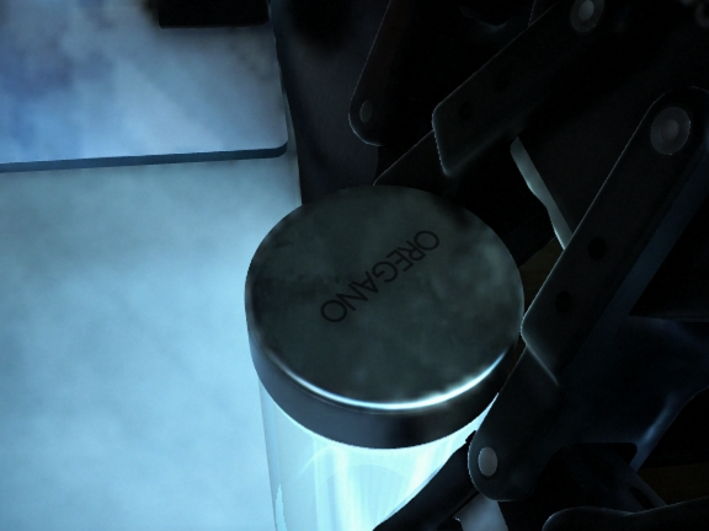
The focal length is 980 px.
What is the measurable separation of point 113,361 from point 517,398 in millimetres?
233

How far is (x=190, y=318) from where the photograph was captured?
14.39 inches

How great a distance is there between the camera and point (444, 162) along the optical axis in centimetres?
16.2

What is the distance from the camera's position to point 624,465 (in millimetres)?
153

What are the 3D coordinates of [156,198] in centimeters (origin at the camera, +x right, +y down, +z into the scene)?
(-8.1, -2.8, 40.3)

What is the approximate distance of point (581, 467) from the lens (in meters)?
0.147

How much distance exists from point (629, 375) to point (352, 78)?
27.1 centimetres

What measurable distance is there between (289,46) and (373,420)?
0.336m

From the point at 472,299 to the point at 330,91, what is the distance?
0.881ft

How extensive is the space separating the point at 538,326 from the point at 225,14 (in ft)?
1.155

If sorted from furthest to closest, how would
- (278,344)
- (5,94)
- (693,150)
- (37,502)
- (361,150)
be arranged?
1. (5,94)
2. (361,150)
3. (37,502)
4. (278,344)
5. (693,150)

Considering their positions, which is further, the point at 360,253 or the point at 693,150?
the point at 360,253

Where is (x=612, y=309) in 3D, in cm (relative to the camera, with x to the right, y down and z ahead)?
(3.4, 0.6, 13.1)

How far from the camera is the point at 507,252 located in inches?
6.30

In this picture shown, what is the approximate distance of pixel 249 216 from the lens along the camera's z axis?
1.311 feet

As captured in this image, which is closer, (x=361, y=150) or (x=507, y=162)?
(x=507, y=162)

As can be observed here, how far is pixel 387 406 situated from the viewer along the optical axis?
0.142m

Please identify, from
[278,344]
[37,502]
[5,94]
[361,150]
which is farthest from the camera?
[5,94]

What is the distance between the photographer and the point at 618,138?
0.457 ft

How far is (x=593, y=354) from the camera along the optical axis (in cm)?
13.6

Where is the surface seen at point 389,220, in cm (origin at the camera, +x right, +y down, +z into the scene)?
(0.6, -0.7, 16.3)

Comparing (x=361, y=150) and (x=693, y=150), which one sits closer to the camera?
(x=693, y=150)

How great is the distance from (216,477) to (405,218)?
187 mm
